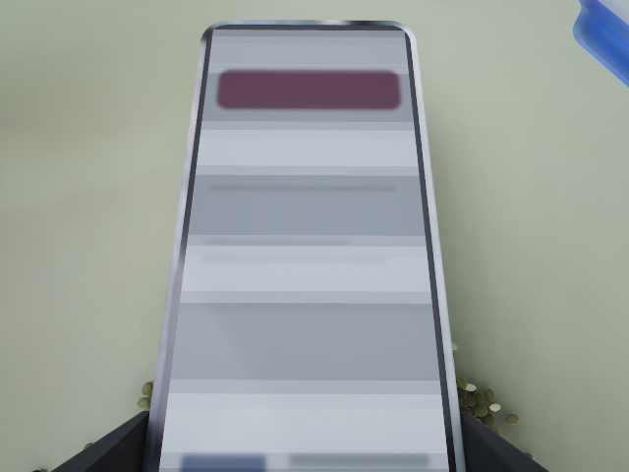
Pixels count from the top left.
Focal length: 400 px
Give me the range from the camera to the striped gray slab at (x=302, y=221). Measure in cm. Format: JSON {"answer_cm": 11.5}
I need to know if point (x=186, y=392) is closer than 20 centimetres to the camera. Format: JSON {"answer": true}
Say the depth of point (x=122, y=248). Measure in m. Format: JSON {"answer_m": 0.187}
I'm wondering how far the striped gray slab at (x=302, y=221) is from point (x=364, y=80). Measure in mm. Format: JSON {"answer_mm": 55}
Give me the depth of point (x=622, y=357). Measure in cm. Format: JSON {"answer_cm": 16.8}
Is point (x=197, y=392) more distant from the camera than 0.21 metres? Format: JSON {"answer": false}
